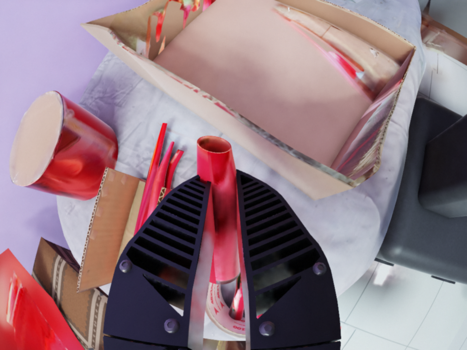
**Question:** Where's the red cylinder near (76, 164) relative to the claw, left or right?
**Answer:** left

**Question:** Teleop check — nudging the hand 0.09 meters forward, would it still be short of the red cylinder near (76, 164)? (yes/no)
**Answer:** yes

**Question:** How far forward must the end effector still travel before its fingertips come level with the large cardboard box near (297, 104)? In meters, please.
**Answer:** 0.189 meters

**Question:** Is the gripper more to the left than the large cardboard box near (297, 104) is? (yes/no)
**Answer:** yes

